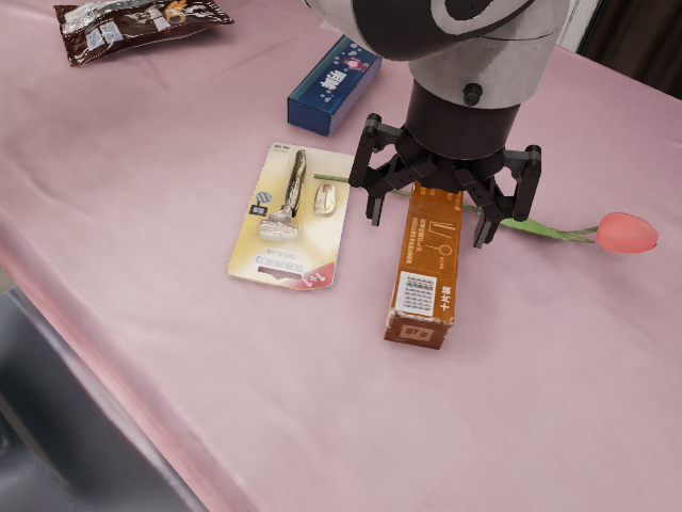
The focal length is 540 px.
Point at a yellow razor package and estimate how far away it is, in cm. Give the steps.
Pixel: (310, 227)
Endpoints: (247, 208), (344, 226)
Size in pixels = √((344 - 247)² + (226 - 208)²) = 99 px
Actual size ≈ 9.8 cm
Distance = focal length × actual size / size in pixels = 540 × 9.8 / 99 = 53.5 cm
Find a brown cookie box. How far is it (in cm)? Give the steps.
Pixel: (425, 306)
Endpoints: (398, 260), (458, 271)
Size in pixels = √((458 - 398)² + (271 - 260)²) = 61 px
Actual size ≈ 4.9 cm
Distance = focal length × actual size / size in pixels = 540 × 4.9 / 61 = 43.4 cm
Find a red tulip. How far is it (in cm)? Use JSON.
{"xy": [616, 233], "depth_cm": 47.2}
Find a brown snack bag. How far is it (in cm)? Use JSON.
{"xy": [156, 24], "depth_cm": 68.0}
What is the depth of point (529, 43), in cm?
30.0
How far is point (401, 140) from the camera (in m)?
0.405
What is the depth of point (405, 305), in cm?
41.8
